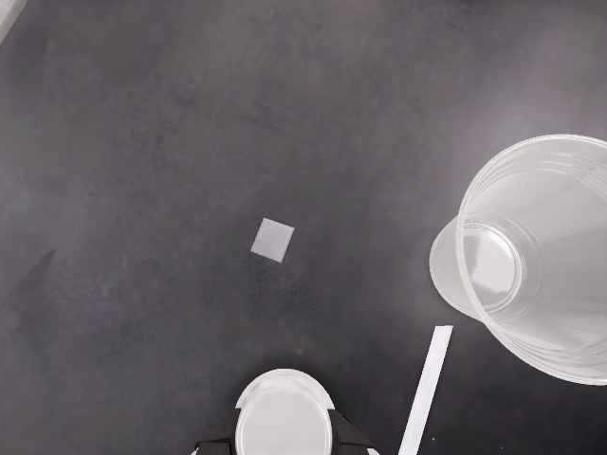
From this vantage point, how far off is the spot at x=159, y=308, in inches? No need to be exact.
8 in
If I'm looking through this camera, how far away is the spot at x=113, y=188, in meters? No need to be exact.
0.20 m
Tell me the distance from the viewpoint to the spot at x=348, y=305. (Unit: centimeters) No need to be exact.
20 cm
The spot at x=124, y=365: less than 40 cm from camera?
Yes
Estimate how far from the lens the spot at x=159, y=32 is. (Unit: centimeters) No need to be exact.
23 cm
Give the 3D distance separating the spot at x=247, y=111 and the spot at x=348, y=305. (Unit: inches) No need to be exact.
5 in
